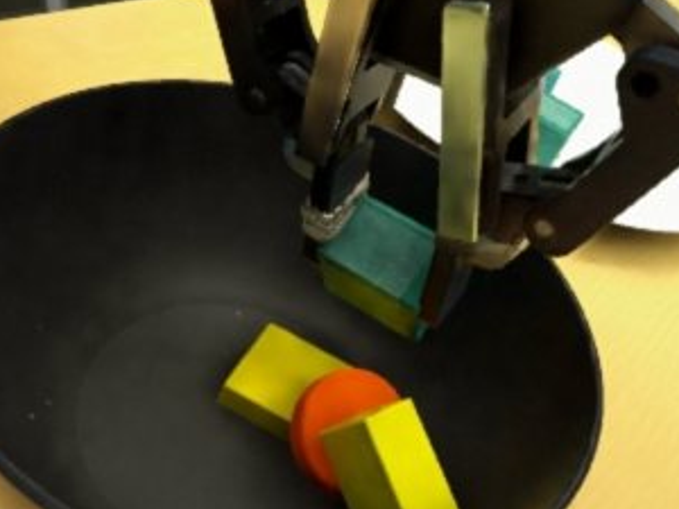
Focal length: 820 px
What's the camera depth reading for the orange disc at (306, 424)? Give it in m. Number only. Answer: 0.229
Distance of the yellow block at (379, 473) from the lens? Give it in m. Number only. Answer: 0.208
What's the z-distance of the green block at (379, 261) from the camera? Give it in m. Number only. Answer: 0.239
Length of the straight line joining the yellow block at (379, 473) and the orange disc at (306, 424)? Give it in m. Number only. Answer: 0.030
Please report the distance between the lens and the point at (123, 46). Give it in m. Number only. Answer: 0.392
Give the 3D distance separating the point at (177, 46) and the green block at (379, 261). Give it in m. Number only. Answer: 0.220
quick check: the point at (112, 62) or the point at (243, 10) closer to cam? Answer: point at (243, 10)
